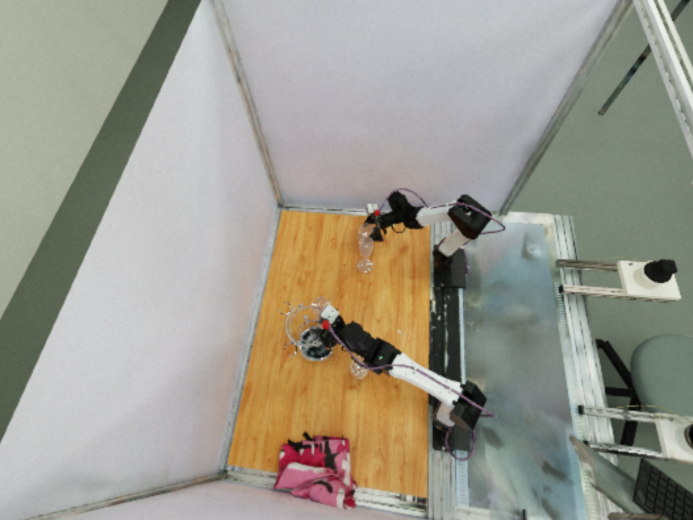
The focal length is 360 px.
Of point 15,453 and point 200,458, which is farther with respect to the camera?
point 200,458

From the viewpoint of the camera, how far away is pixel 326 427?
1.291m

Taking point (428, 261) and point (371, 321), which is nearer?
point (371, 321)

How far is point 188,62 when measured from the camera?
0.875 meters

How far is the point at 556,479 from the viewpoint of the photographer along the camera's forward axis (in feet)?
3.963

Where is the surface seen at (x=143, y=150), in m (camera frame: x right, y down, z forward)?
(-0.422, -0.226, 0.723)

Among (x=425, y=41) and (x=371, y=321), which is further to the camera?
(x=371, y=321)

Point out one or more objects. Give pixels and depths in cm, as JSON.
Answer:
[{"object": "silver wine glass rack", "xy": [307, 350], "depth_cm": 139.8}, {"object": "pink folded camouflage cloth", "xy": [318, 474], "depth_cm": 114.5}]

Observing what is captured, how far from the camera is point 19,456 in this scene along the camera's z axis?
478 millimetres

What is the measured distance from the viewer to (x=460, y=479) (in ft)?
3.967

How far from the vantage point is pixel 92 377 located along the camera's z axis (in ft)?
2.009

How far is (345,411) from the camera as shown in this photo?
4.315 ft

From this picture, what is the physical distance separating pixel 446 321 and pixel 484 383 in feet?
0.860

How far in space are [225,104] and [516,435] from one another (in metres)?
1.468

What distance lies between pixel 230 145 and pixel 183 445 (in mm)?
925

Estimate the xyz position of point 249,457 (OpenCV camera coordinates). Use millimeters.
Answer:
(-353, 714, 1246)

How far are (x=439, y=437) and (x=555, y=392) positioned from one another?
1.508 feet

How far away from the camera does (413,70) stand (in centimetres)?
111.8
